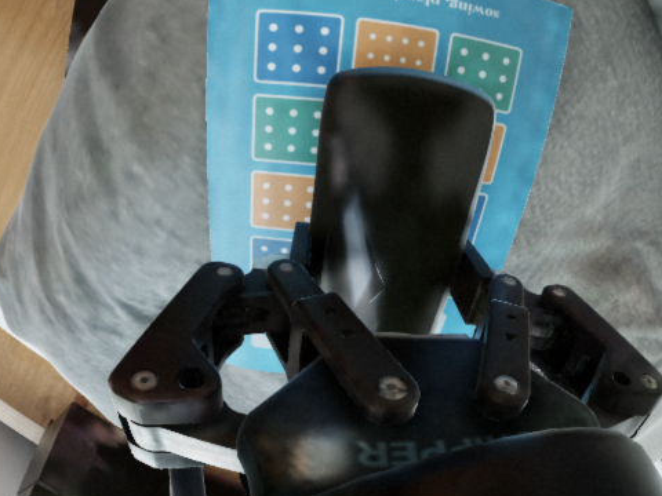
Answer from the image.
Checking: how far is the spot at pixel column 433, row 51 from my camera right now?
About 0.139 m
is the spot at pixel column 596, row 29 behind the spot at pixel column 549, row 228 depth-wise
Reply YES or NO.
NO
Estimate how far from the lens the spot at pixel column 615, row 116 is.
About 0.198 m
